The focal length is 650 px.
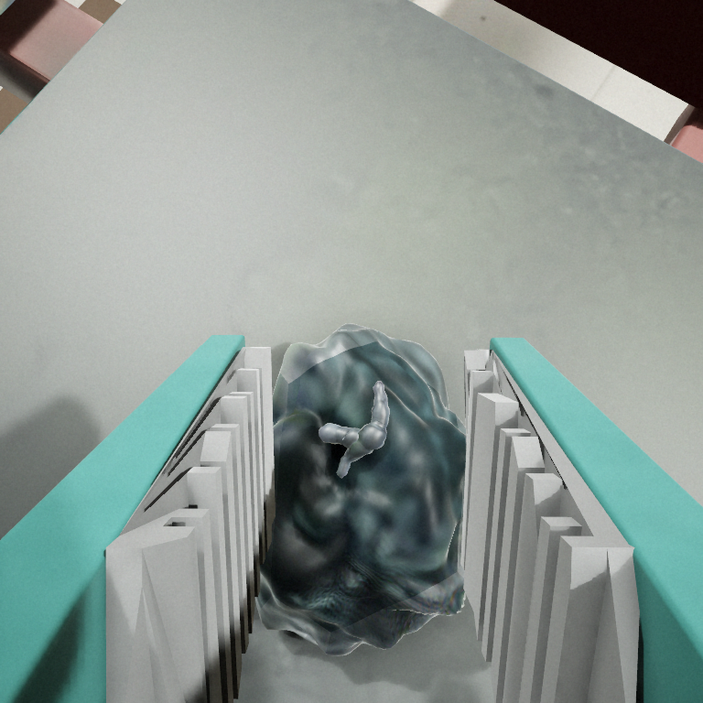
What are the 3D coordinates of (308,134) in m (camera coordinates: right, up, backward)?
(-0.013, 0.064, -0.193)

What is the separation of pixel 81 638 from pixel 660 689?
1.17 inches

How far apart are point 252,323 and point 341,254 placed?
0.03 meters

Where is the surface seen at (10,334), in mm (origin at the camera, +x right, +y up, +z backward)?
(-92, 5, -177)

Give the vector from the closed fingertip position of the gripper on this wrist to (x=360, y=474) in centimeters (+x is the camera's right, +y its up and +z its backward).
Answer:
(0.0, -1.4, -4.6)

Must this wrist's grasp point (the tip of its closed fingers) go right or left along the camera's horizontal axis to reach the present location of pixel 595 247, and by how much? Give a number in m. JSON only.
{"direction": "right", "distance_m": 0.066}

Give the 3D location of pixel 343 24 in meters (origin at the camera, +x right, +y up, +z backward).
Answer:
(-0.002, 0.101, -0.203)

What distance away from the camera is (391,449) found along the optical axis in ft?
0.41

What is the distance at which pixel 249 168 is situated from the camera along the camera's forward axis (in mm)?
190

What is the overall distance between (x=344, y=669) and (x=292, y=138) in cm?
14.4

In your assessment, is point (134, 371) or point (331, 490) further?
point (134, 371)

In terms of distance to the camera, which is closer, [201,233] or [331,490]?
[331,490]

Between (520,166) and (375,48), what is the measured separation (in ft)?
0.19

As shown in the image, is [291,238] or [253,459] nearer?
[253,459]

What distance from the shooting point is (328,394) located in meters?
0.13

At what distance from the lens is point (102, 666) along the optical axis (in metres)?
0.04

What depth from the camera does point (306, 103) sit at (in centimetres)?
19.5

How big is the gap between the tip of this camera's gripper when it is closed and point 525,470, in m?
0.03

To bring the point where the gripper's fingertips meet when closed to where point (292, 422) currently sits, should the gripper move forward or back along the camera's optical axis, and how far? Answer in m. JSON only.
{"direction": "forward", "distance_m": 0.050}

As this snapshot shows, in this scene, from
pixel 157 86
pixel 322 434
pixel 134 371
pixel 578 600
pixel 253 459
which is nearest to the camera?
pixel 578 600

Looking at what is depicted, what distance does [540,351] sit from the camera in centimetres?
17.5

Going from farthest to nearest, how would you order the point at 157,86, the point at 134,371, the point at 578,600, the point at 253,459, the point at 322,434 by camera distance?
the point at 157,86
the point at 134,371
the point at 322,434
the point at 253,459
the point at 578,600

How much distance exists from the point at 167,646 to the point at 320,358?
0.10 metres

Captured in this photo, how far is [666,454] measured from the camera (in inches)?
6.60

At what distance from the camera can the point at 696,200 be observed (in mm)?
186

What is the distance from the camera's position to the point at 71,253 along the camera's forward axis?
18.3 centimetres

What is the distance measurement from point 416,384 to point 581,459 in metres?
0.09
